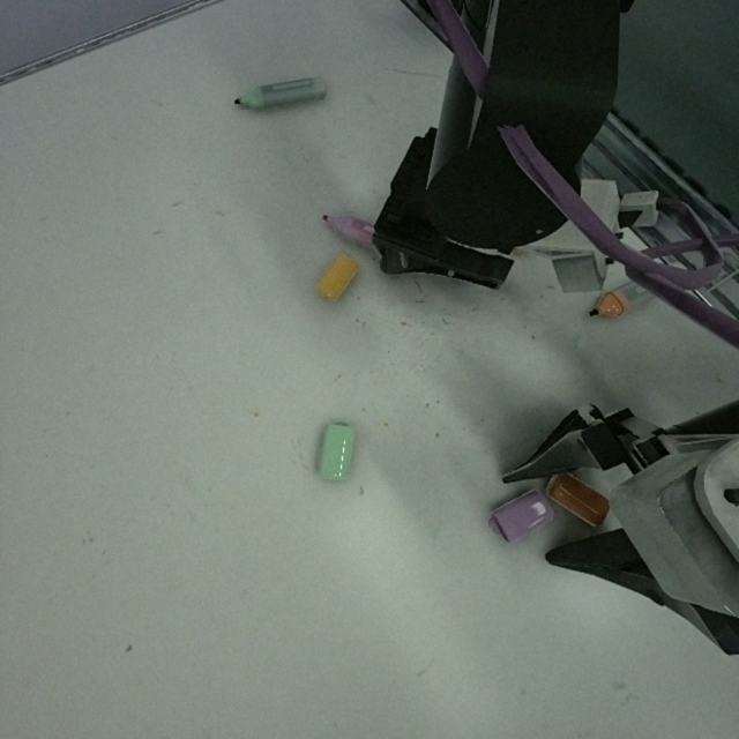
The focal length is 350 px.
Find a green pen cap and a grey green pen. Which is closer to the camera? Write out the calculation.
Green pen cap: at (329, 455), depth ≈ 27.2 cm
Grey green pen: at (304, 88), depth ≈ 39.3 cm
Depths: 27.2 < 39.3
Closer: green pen cap
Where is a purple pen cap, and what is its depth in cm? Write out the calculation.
Position in the image: (500, 522)
Endpoints: (492, 532), (548, 501)
Apparent size = √((548 − 492)² + (532 − 501)²) = 64 px
True size ≈ 4.8 cm
Distance from the camera = focal length × true size / apparent size = 350 × 4.8 / 64 = 26.2 cm
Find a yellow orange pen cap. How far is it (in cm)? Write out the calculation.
Position in the image: (345, 267)
Endpoints: (323, 295), (349, 258)
Apparent size = √((349 − 323)² + (295 − 258)²) = 45 px
True size ≈ 4.3 cm
Distance from the camera = focal length × true size / apparent size = 350 × 4.3 / 45 = 33.4 cm
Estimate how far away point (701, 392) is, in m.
0.305
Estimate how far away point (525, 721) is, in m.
0.239
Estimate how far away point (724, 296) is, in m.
0.331
